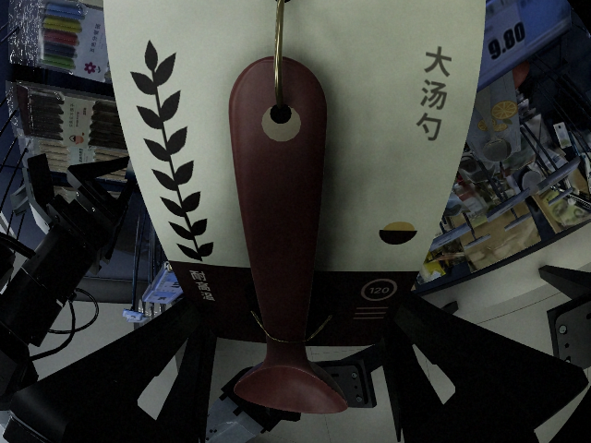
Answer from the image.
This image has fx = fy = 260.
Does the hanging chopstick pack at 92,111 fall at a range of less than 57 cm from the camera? Yes.
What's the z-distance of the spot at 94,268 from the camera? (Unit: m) I'd say 0.210 m.
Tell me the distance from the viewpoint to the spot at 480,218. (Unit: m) About 0.771 m.
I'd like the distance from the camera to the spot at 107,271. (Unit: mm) Looks like 1313 mm.
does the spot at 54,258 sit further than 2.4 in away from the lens Yes.
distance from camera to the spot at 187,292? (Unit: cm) The spot at 187,292 sits about 7.6 cm away.
